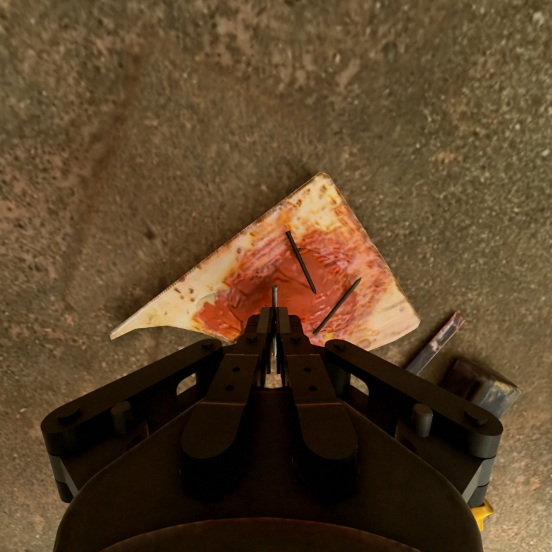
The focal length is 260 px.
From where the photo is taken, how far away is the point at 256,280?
0.590 feet

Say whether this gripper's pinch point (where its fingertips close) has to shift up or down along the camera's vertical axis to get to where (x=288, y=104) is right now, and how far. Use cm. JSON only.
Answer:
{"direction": "up", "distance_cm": 14.4}

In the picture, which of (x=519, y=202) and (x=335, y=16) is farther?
(x=519, y=202)

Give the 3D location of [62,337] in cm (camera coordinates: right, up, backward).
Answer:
(-18.2, -5.3, -22.2)

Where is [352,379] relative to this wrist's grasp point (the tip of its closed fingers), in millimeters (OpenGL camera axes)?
(69, -62, -78)

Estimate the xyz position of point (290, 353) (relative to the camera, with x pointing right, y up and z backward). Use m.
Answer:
(0.006, -0.031, -0.103)

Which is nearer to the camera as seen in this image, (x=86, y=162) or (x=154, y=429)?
(x=154, y=429)

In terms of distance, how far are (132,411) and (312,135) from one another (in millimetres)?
184

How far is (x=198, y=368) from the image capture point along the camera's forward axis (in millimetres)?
99

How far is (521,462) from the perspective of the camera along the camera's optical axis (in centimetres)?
25.5

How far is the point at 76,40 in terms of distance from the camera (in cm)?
16.2

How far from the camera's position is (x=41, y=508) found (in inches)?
10.84

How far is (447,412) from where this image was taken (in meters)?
0.073

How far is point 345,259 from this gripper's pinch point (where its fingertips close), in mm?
68

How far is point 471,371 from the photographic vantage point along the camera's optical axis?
8.03 inches

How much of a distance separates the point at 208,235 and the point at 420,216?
16.0 cm

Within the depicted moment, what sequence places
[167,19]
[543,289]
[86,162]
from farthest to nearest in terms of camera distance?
[543,289] > [86,162] > [167,19]

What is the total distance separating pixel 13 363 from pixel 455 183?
0.390 metres

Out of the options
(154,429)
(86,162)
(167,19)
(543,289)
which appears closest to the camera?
(154,429)

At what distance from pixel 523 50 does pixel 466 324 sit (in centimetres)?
19.1

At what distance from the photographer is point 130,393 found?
0.081 meters

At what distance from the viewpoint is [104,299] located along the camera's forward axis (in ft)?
0.697

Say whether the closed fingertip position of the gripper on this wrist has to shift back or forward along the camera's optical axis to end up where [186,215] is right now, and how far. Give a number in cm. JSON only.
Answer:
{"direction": "forward", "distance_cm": 4.1}

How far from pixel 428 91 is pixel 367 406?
0.652 feet

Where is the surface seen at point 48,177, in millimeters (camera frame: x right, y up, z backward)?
(-162, 70, -186)

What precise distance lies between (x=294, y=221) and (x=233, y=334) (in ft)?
0.301
